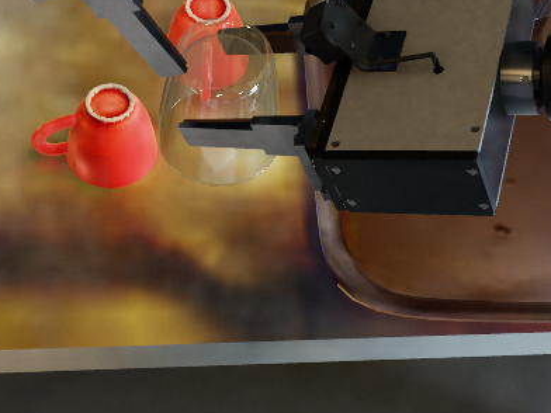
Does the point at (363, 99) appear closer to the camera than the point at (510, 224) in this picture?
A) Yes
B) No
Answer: A) Yes
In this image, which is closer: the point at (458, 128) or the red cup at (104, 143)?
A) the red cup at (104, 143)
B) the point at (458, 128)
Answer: B) the point at (458, 128)
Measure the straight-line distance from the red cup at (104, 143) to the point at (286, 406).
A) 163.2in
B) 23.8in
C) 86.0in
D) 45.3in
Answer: B) 23.8in
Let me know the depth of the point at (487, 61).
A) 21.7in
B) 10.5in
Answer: A) 21.7in
